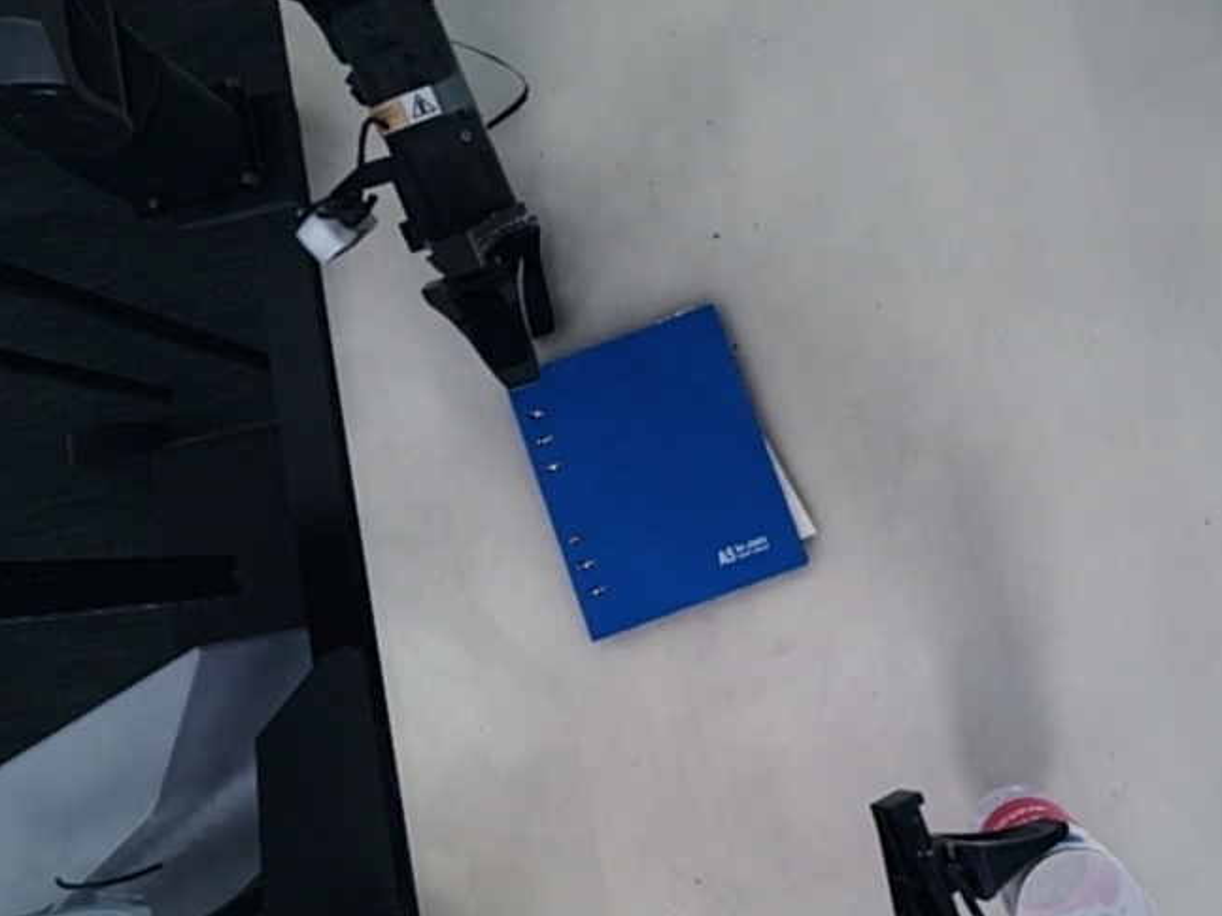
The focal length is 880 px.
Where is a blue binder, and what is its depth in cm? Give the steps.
Location: (673, 437)
Edges: (613, 339), (708, 600)
Span in pixels = √((708 − 613)² + (600 − 339)²) = 278 px
Physical span ≈ 18.7 cm
Depth = focal length × physical span ÷ span in pixels = 880 × 18.7 ÷ 278 = 59.2 cm
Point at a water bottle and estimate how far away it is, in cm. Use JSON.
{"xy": [1045, 905], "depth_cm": 40.0}
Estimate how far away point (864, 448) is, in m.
0.598
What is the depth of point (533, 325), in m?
0.609
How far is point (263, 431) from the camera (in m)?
1.270
